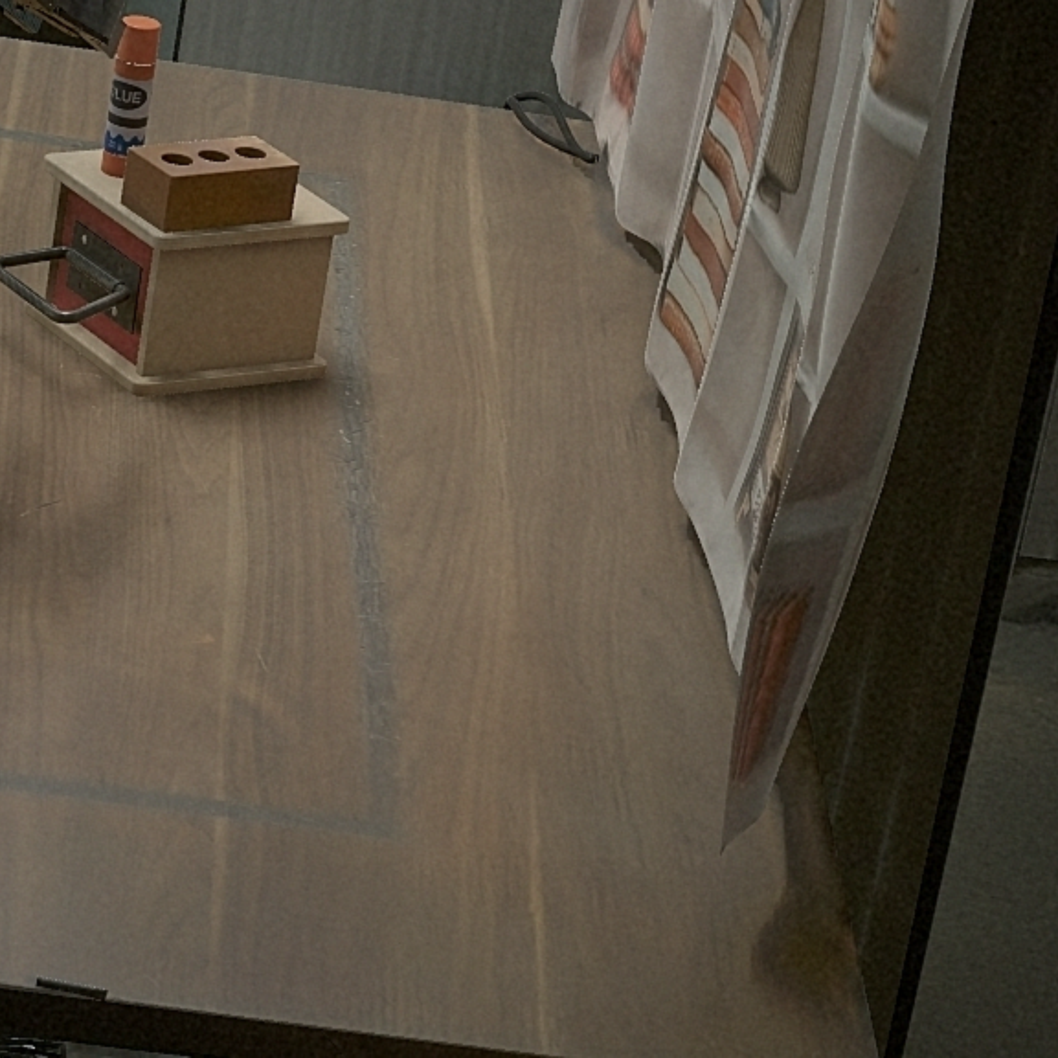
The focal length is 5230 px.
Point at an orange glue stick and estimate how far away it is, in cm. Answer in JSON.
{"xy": [138, 89], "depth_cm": 338.2}
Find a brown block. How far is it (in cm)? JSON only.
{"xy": [252, 168], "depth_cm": 334.4}
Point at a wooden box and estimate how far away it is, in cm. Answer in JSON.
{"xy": [241, 337], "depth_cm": 339.9}
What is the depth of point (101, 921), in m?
2.708
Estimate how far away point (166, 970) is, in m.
2.669
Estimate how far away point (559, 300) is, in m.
3.639
